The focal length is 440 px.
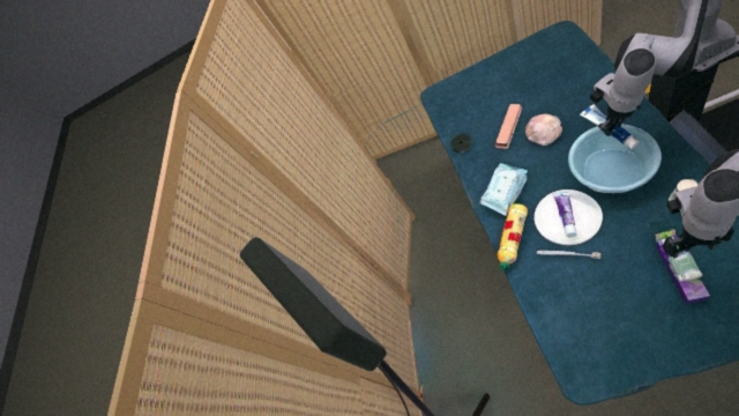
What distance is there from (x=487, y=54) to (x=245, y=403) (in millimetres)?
2176

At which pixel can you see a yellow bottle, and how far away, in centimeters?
(512,232), 145.8 centimeters

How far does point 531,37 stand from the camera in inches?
74.92

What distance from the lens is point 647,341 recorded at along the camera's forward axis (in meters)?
1.218

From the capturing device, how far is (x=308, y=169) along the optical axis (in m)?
1.520

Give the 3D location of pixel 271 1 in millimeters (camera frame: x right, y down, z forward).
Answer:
(-424, -896, 1892)

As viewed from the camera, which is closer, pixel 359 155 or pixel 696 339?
pixel 696 339

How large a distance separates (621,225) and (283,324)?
1088mm

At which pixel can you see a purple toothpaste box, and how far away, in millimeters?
(685,288), 1208 millimeters

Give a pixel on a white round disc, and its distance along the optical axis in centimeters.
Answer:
[550, 213], 148.1 centimeters

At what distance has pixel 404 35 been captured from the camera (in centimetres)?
211.1

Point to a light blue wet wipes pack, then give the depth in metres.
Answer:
(500, 201), 1.523 metres

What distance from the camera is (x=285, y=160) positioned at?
4.558 ft

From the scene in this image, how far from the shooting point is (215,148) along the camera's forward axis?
1073 mm

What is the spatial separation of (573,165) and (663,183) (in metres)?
0.278

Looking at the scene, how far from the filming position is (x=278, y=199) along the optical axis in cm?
130.4

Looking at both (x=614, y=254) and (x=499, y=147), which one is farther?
(x=499, y=147)

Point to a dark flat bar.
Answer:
(301, 306)

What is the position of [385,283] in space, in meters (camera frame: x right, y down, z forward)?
(0.073, 0.354, 2.039)

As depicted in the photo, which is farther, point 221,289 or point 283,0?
point 283,0

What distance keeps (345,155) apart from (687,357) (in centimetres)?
130.9

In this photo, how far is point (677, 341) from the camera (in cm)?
119.1
